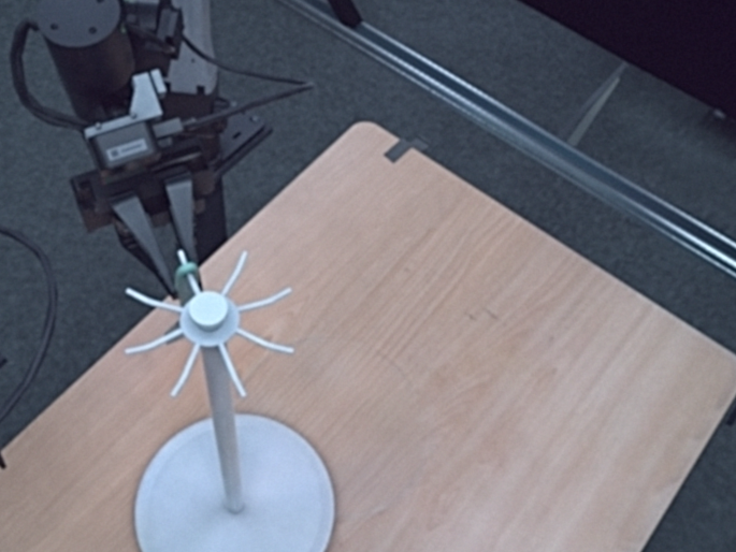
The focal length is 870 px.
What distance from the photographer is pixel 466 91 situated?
2.050 meters

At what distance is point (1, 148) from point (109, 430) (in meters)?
1.179

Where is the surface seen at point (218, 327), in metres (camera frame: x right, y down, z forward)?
(-0.097, 0.033, 0.558)

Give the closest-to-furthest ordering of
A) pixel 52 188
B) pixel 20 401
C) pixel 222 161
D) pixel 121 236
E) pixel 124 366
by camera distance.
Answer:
pixel 121 236 → pixel 124 366 → pixel 222 161 → pixel 20 401 → pixel 52 188

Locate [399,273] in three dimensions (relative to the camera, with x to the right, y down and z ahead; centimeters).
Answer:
(3.8, -0.3, 108.6)

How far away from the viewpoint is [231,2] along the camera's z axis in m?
2.202

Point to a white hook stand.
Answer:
[244,549]

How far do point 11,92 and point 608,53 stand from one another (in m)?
1.454

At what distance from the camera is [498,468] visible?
963mm

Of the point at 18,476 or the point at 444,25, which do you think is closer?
the point at 18,476

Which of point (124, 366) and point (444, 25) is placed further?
point (444, 25)

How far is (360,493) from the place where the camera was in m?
0.933

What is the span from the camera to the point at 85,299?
5.623 feet

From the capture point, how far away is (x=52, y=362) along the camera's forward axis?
5.363 feet

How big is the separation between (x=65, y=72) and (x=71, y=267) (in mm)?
1208

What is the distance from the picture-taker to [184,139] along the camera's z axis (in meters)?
1.066

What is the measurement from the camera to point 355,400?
3.249 ft

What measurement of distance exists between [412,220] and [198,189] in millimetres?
502
